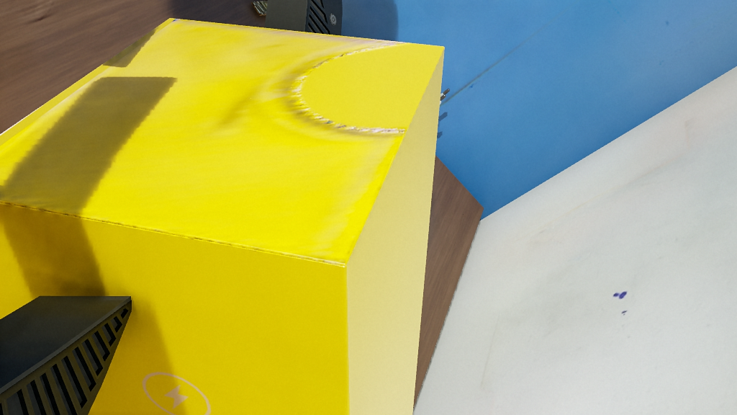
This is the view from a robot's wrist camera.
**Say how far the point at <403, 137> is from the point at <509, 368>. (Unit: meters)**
0.364 meters

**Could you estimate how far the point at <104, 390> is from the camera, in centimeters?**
21.5 centimeters

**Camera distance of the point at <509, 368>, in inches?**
20.0 inches

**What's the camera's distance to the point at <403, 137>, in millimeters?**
194 millimeters

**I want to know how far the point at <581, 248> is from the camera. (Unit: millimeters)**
576 millimeters

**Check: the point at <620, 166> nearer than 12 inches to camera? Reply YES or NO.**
NO

